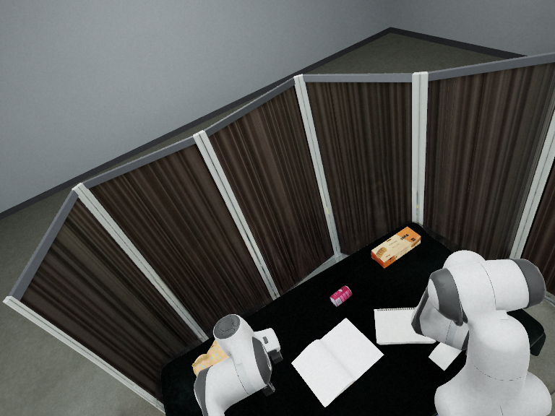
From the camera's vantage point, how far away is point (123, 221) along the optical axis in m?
1.479

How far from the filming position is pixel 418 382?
1221 millimetres

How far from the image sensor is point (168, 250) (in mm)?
1652

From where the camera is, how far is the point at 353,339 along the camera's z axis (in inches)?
54.65

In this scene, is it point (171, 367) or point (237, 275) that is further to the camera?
point (237, 275)

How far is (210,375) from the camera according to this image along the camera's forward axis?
30.78 inches

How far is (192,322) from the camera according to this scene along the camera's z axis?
6.549 feet

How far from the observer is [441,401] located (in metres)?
0.835

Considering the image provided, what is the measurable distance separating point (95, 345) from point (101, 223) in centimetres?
47.3

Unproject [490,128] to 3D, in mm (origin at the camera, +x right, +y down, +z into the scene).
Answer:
(827, -308, 1337)

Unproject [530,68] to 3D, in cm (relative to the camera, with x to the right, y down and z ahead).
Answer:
(85.2, -47.2, 116.0)

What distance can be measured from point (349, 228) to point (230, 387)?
4.822ft

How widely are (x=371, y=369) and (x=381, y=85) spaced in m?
1.091

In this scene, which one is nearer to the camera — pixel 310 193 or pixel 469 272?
pixel 469 272

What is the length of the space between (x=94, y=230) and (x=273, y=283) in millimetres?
1056

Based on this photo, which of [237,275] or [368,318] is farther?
[237,275]

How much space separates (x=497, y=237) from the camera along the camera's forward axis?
1734 millimetres
